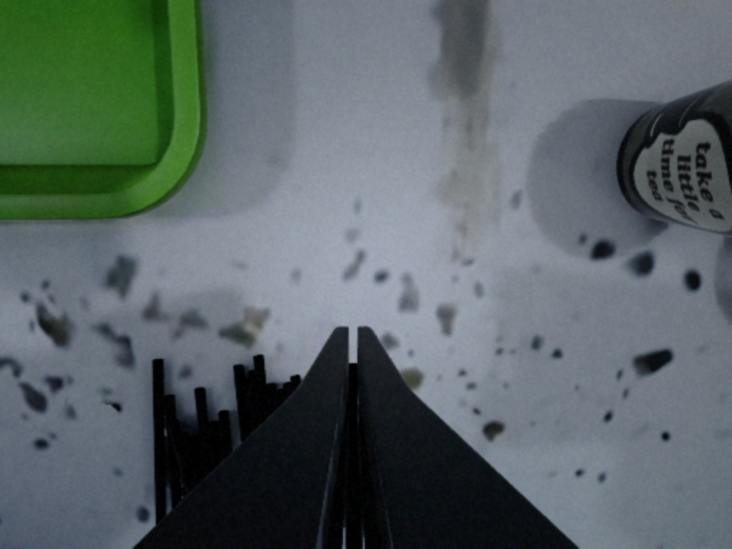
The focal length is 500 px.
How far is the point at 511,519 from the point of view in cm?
5.2

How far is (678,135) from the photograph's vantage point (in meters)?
0.181

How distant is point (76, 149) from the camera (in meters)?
0.201

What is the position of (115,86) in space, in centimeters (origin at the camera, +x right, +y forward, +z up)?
(-10.1, 19.9, 7.5)

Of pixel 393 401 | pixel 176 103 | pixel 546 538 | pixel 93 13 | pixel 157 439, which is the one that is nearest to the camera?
pixel 546 538

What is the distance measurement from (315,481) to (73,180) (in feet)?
0.554

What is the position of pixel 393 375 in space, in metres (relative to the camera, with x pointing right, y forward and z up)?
(0.005, 0.087, -0.018)

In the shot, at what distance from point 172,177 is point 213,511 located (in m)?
0.137

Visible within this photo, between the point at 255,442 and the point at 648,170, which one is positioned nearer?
the point at 255,442

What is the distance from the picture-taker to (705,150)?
16.6cm

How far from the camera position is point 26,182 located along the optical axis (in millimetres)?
177

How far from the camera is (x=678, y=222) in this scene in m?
0.202

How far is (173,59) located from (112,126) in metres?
0.057

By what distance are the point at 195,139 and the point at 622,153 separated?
0.582 ft

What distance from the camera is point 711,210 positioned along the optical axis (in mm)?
172

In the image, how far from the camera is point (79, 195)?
0.543 ft

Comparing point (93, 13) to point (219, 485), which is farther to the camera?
point (93, 13)

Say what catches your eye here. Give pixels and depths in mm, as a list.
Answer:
- black straw [169, 415]: 219 mm
